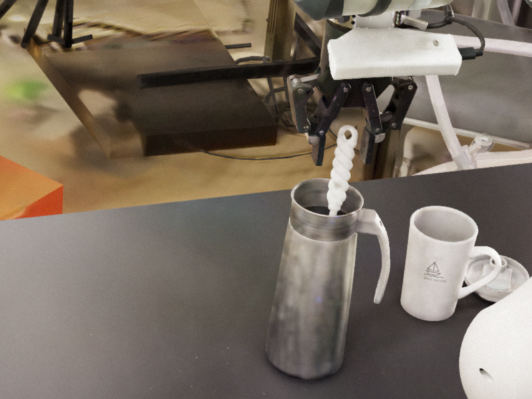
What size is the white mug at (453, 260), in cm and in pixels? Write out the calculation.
Physical size ≈ 14.0 cm
Opposite edges: (446, 319), (459, 210)
Size in the image = √((459 - 446)² + (319 - 210)²) = 110 px
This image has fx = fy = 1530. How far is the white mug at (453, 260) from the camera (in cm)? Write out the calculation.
Distance from the camera = focal length · physical size / size in the image = 1530 · 14.0 / 110 = 194.7 cm
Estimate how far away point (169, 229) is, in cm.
208.9
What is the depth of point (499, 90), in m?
3.13
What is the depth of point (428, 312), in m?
1.95
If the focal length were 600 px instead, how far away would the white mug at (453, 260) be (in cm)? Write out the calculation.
Distance from the camera = focal length · physical size / size in the image = 600 · 14.0 / 110 = 76.4 cm
